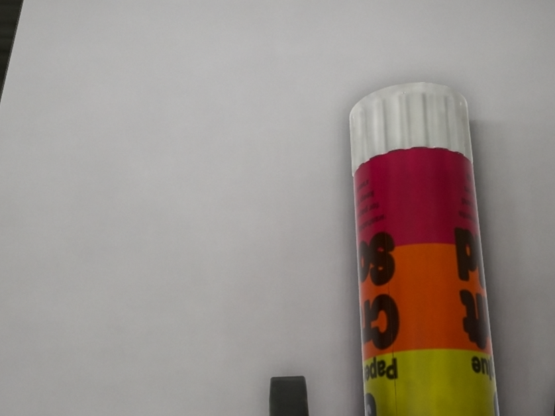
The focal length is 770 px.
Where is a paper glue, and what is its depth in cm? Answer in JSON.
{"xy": [414, 255], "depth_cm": 17.0}
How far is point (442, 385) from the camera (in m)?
0.16
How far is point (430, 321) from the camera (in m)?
0.17
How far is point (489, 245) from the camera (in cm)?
20.1
